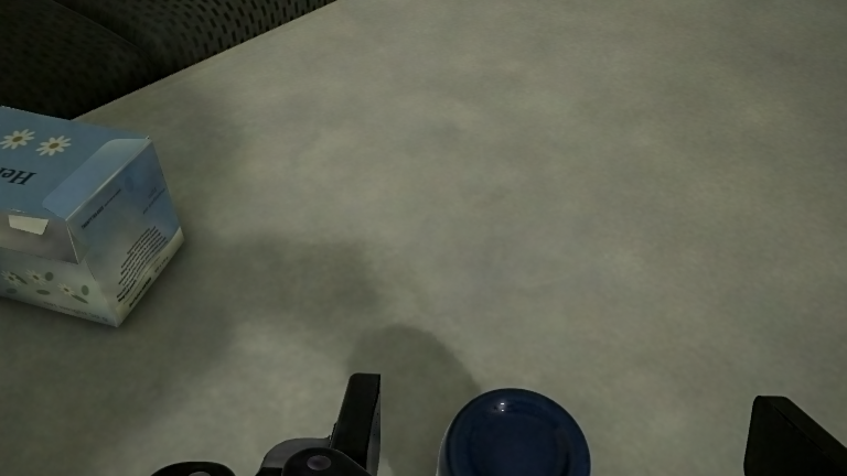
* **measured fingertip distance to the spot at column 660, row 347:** 21.3 cm
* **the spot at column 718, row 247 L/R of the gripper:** right
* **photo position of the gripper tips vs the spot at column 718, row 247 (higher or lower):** lower
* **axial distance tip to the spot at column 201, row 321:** 18.5 cm
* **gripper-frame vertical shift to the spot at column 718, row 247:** down by 2.0 cm
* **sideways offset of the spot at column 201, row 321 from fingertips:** left by 16.1 cm
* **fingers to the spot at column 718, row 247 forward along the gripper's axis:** 24.9 cm
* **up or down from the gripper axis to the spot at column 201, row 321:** down
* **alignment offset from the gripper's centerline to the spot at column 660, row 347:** right by 9.1 cm, then down by 6.0 cm
